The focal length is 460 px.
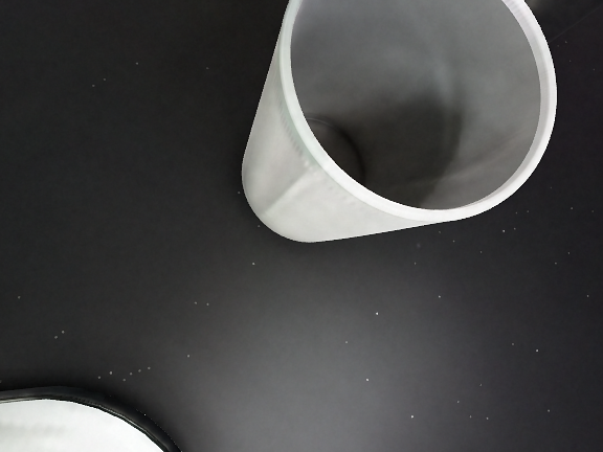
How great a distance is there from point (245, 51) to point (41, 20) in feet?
0.33

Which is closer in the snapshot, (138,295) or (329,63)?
(329,63)

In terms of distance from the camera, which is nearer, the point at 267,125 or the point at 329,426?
the point at 267,125

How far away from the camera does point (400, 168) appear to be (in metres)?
0.22

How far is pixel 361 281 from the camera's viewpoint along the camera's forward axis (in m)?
0.25

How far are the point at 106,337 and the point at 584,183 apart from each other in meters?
0.29

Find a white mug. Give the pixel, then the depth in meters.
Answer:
[356, 74], 0.203 meters

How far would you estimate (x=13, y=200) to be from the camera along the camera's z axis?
0.688 feet

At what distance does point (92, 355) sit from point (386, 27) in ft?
0.61

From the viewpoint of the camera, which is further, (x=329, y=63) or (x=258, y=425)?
(x=258, y=425)

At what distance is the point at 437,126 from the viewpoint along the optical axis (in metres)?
0.19

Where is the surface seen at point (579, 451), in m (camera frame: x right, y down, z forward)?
(0.159, 0.129, 0.266)

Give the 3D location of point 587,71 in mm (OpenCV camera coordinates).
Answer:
(189, -102, 307)

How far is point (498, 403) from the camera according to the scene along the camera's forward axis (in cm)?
25.7

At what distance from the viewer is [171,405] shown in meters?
0.21

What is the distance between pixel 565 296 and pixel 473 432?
9.9 cm

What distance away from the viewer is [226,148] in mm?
238

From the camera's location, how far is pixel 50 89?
221 mm
